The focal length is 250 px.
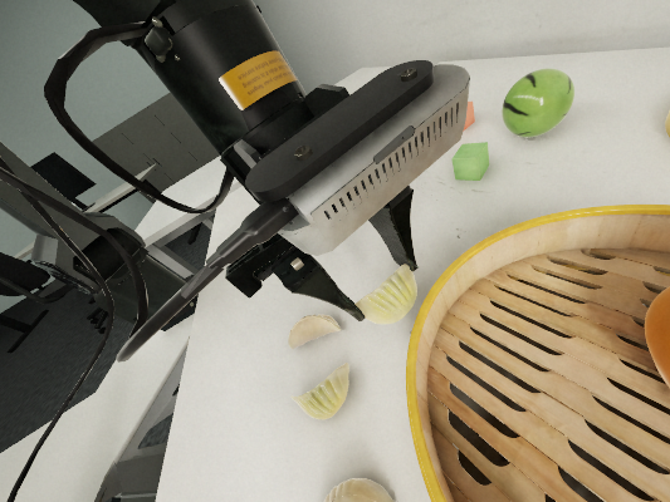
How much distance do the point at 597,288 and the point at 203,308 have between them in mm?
476

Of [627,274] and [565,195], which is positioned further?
[565,195]

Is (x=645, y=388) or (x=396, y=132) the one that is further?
(x=645, y=388)

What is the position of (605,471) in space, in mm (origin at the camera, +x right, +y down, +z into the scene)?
(144, 117, 120)

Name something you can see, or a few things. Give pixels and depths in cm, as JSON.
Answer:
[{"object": "bamboo steamer", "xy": [455, 303], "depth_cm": 19.3}, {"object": "green cube", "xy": [466, 168], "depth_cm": 31.0}, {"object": "green toy watermelon", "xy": [529, 113], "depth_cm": 28.0}]

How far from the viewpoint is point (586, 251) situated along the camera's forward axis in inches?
6.73

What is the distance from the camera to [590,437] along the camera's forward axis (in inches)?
4.46

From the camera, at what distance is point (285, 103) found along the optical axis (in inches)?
4.81

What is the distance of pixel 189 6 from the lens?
101 mm

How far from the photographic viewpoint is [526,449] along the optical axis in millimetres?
123

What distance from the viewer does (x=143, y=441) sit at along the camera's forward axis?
1.33 metres

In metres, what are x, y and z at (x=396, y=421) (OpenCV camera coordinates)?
(0.048, 0.128, 0.185)

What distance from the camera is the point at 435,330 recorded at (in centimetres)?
18.2

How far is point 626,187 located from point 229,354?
457mm

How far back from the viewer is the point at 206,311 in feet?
1.35

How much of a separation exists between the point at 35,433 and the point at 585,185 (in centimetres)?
84.4

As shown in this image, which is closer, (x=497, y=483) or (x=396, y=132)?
(x=396, y=132)

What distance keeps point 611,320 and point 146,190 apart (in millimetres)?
271
